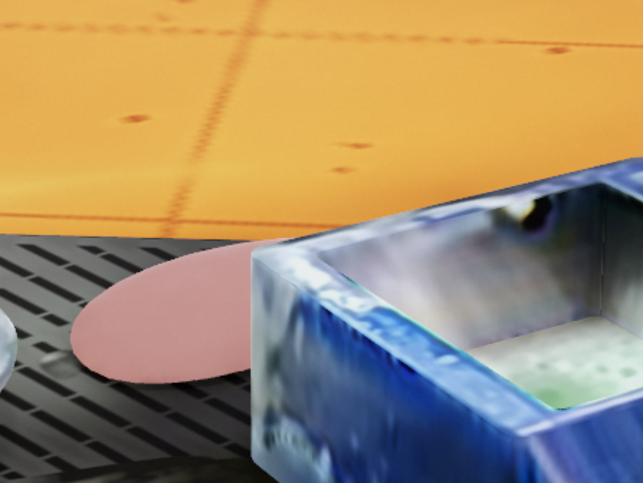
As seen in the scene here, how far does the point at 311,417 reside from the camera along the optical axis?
829 millimetres

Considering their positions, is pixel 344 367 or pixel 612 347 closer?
pixel 344 367

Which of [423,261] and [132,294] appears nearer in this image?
[423,261]

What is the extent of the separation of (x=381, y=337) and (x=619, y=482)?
8.0cm

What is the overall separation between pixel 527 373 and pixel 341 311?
0.297ft

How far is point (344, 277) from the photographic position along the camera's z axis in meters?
0.827

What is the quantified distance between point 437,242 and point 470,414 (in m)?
0.124

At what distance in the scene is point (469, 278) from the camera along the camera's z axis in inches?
34.52

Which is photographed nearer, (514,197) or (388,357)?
(388,357)

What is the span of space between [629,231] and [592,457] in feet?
0.494

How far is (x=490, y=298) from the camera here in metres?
0.884

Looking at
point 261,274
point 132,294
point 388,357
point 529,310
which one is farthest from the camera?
point 132,294

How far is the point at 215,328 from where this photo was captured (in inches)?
36.89

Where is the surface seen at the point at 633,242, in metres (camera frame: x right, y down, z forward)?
(0.097, 0.000, 0.885)

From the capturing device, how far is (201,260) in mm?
987

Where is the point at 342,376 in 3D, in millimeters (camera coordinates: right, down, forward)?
(6, 38, 807)

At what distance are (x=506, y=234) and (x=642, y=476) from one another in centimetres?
13.6

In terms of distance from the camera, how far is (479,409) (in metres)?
0.750

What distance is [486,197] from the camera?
2.889ft

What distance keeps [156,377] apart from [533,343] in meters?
0.122

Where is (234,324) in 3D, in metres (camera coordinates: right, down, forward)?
(-0.029, 0.027, 0.940)

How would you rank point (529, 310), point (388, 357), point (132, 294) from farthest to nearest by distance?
point (132, 294)
point (529, 310)
point (388, 357)

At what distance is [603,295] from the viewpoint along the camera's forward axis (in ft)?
2.967
